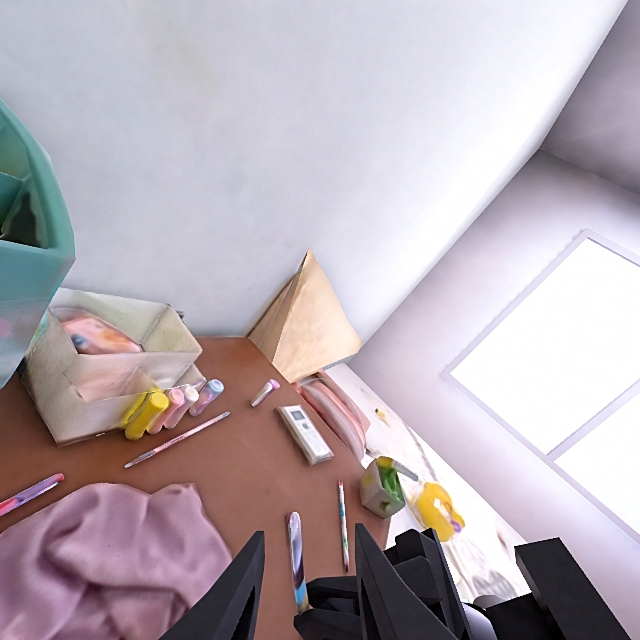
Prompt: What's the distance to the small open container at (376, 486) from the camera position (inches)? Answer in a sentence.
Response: The range from the camera to the small open container at (376, 486) is 19.8 inches.

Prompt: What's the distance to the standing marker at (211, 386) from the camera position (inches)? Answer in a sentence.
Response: The range from the camera to the standing marker at (211, 386) is 15.4 inches.

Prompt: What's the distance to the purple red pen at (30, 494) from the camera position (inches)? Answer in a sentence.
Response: The range from the camera to the purple red pen at (30, 494) is 8.9 inches.

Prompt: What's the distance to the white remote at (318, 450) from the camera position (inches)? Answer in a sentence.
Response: The range from the camera to the white remote at (318, 450) is 20.6 inches.

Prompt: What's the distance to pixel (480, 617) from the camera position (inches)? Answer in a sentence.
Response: The range from the camera to pixel (480, 617) is 7.1 inches.

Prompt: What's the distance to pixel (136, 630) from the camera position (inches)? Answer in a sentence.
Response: The range from the camera to pixel (136, 630) is 8.0 inches.

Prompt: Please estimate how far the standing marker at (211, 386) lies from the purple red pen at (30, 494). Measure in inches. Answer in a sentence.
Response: Measured point to point, the standing marker at (211, 386) and the purple red pen at (30, 494) are 7.6 inches apart.

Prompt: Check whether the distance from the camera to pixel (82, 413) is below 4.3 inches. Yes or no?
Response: No

